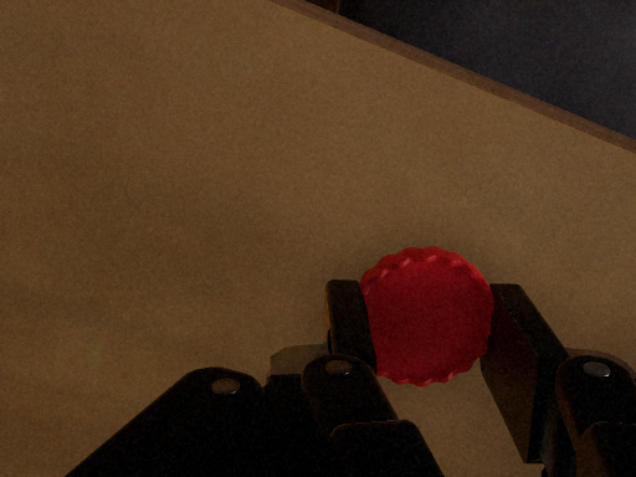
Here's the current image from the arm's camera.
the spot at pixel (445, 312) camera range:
167mm.
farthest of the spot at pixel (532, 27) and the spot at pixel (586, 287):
The spot at pixel (532, 27).
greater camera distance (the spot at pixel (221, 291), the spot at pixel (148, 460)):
The spot at pixel (221, 291).
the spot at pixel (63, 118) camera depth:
183mm.
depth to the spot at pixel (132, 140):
186mm.
